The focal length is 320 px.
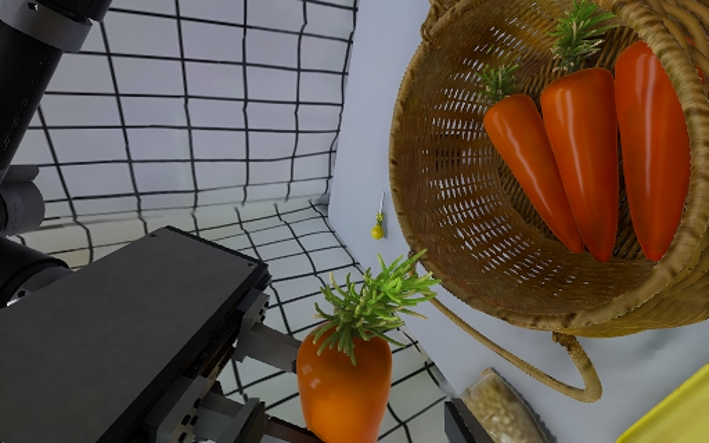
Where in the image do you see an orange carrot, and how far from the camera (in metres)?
(331, 388), 0.138 metres

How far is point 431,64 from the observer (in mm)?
255

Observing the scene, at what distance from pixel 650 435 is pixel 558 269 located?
0.480 ft

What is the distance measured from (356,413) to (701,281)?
0.159 metres

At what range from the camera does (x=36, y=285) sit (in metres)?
0.166

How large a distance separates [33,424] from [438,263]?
0.230 metres

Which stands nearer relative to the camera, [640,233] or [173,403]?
[173,403]

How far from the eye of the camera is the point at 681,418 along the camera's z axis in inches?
9.55

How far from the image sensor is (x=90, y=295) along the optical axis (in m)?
0.165

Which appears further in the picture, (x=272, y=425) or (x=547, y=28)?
(x=547, y=28)

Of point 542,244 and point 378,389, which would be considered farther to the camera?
point 542,244

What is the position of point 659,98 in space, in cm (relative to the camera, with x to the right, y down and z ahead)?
(18.3, -7.4, 19.3)

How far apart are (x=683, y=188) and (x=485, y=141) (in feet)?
0.531

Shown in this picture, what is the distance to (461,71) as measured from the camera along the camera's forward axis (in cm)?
28.6

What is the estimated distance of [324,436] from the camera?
151mm

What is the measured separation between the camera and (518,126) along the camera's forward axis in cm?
27.5

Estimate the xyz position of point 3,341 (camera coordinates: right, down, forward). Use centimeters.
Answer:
(-14.4, 4.9, 13.2)

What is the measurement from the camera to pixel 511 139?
279 mm
